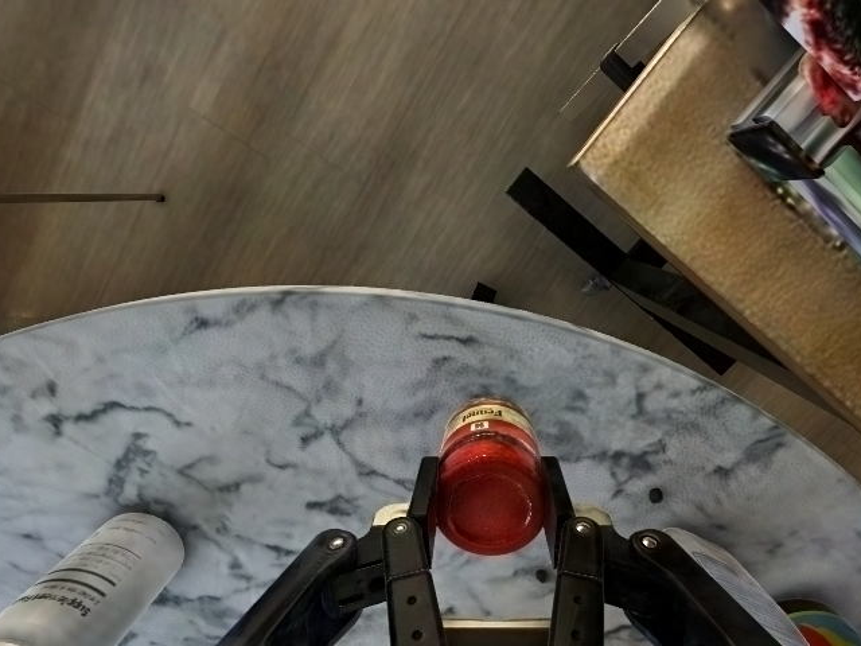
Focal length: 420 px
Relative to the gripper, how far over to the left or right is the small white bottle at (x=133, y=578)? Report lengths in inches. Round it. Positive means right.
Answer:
-7
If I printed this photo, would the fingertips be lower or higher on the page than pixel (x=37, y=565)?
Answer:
higher
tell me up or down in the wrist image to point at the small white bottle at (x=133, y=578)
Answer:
down
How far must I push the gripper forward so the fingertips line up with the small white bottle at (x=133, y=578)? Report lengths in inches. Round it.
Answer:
1
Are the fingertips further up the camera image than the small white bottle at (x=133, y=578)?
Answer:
yes
